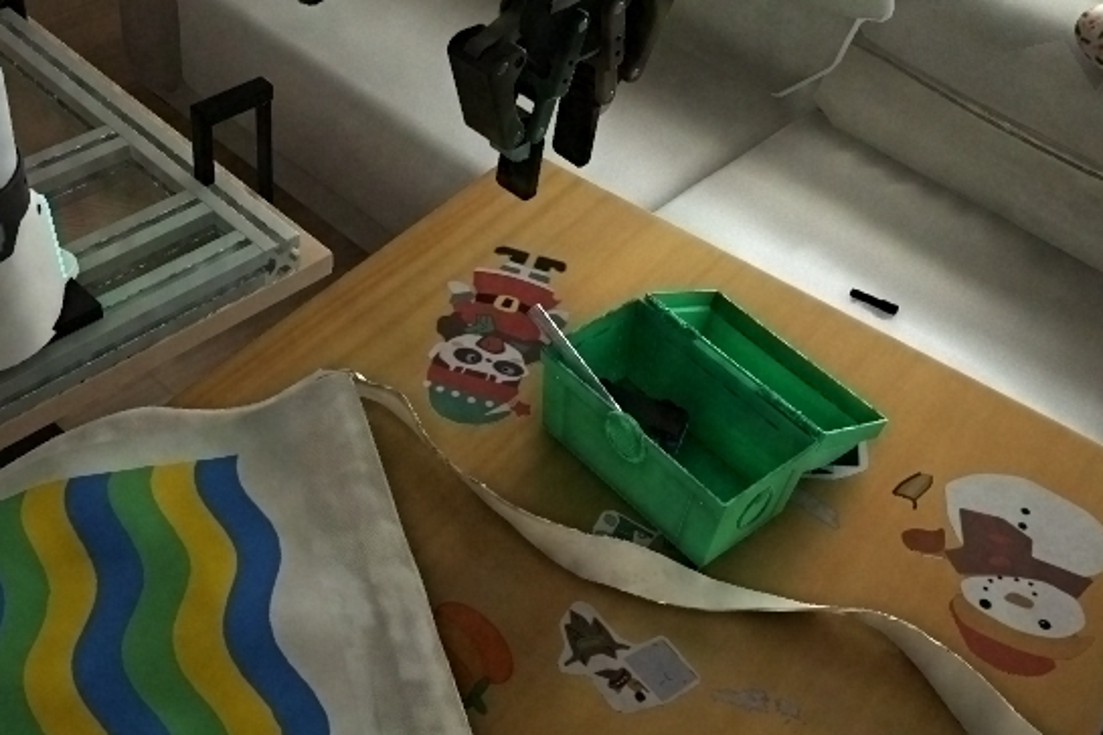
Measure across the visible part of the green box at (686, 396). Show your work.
Actual span ≈ 14.3 cm
Edges: (599, 317), (791, 491)
Apparent span = √((791 − 599)² + (491 − 317)²) = 259 px
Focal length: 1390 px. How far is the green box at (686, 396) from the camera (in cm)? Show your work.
Depth = focal length × actual span ÷ apparent span = 1390 × 14.3 ÷ 259 = 76.7 cm
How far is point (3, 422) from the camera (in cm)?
103.6
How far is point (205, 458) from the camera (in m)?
0.748
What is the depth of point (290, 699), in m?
0.646
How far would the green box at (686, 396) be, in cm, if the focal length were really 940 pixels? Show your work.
Depth = focal length × actual span ÷ apparent span = 940 × 14.3 ÷ 259 = 51.9 cm
